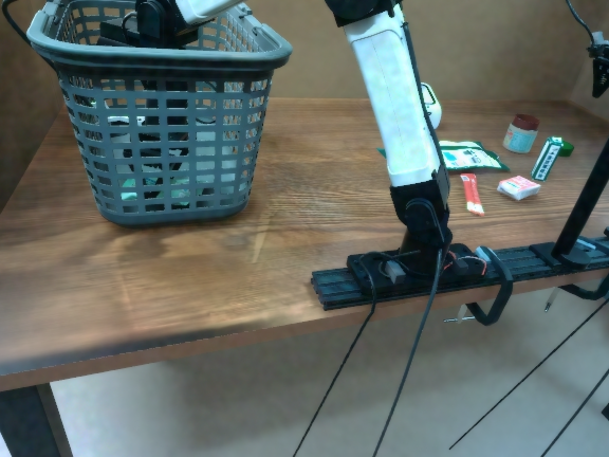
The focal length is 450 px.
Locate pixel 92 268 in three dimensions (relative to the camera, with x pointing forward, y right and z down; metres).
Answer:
(0.614, -0.284, 0.053)

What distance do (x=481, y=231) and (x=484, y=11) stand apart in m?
0.822

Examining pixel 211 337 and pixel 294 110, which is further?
pixel 294 110

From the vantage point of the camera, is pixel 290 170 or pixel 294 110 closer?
pixel 290 170

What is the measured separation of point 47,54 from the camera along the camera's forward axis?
0.489 m

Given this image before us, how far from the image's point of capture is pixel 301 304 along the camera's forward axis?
604 mm

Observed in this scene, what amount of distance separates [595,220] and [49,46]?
95.4 cm

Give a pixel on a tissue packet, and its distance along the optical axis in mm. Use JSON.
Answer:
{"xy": [528, 187], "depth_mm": 901}

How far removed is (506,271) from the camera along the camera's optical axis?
2.179 ft

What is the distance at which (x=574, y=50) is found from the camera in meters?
1.477

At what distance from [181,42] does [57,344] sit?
39.8 centimetres

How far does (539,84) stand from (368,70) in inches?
50.30

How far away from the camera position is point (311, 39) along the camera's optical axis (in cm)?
119.0

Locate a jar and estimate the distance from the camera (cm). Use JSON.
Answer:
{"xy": [523, 130], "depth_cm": 108.5}

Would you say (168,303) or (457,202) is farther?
(457,202)

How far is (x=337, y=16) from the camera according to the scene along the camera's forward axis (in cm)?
48.2

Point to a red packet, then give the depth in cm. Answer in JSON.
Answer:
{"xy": [469, 183], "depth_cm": 92.9}

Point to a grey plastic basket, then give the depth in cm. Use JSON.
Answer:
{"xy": [92, 62], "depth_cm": 48.9}

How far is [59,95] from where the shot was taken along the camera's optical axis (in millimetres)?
1015

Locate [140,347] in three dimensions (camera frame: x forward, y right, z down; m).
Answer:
(0.517, -0.186, 0.135)

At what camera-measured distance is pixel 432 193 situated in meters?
0.545
